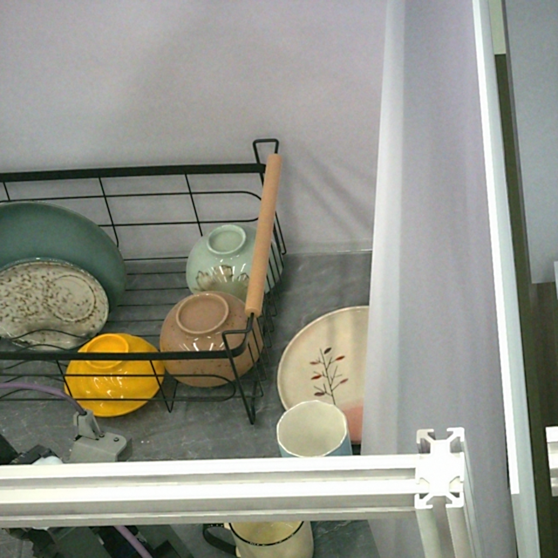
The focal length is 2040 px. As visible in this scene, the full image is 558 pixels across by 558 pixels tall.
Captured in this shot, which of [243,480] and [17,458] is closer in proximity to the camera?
[243,480]

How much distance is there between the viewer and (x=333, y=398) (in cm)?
249.0

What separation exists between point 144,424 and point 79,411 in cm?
29.2

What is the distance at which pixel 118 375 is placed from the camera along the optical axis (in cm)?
242.4

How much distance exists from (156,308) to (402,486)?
4.581ft

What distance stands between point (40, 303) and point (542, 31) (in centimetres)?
73.5

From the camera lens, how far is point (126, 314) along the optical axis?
8.654 ft

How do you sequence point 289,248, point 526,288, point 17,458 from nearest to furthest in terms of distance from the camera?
point 17,458 < point 289,248 < point 526,288

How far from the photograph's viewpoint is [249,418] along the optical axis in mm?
2464

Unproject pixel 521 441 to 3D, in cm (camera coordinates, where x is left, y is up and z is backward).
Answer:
(-19.4, -13.0, -163.6)

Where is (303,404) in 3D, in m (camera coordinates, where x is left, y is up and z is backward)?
(-0.029, -0.144, -2.359)

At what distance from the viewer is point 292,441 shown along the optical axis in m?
2.386

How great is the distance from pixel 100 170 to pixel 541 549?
100.9cm

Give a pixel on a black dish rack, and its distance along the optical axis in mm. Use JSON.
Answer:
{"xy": [274, 173], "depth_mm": 2478}

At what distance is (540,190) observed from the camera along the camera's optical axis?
2516 millimetres

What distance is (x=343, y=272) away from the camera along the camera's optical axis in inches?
103.43

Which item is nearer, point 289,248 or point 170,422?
point 170,422

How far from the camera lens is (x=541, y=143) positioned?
96.60 inches
